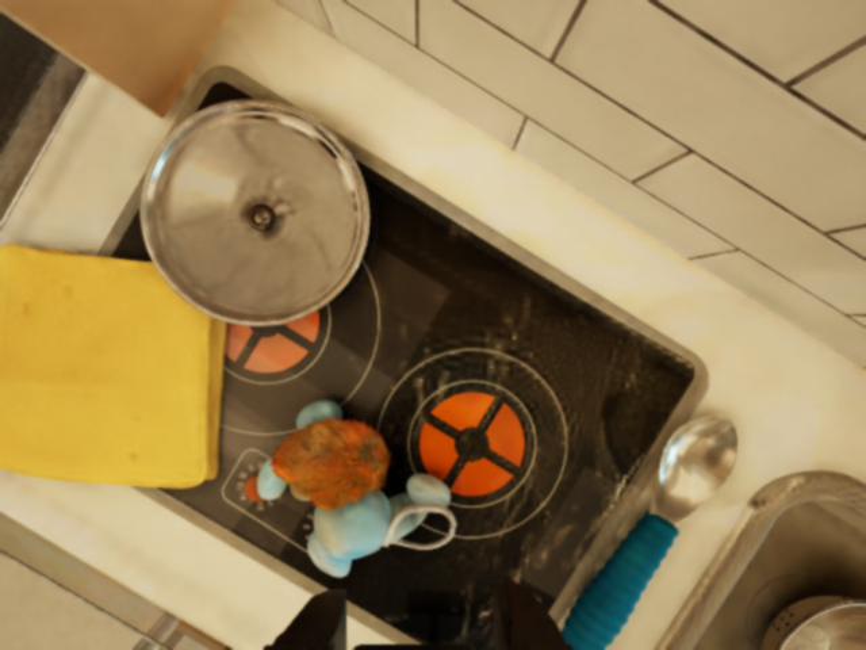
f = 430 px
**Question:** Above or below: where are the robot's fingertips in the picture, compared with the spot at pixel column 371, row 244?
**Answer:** In the picture, the robot's fingertips are below the spot at pixel column 371, row 244.

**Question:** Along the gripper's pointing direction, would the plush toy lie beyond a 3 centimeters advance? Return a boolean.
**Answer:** false

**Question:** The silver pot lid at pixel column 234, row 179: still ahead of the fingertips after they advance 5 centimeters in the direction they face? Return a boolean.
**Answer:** false

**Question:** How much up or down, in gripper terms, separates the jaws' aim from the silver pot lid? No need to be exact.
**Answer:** In the gripper's frame, the silver pot lid sits relative to its pointing line, up or down, at 17 centimeters up.

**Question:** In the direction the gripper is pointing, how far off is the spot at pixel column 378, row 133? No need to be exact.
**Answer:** Only counting the approach direction, the spot at pixel column 378, row 133 is forward of the fingertip plane by 5 centimeters.

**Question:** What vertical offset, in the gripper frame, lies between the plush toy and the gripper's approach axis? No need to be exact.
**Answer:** Viewed through the wrist-mounted camera, the plush toy is displaced vertically from the gripper's boresight by 4 centimeters up.

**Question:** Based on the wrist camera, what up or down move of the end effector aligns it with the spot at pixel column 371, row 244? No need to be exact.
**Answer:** In the gripper frame, the vertical correction needed to align with the spot at pixel column 371, row 244 is 14 centimeters up.

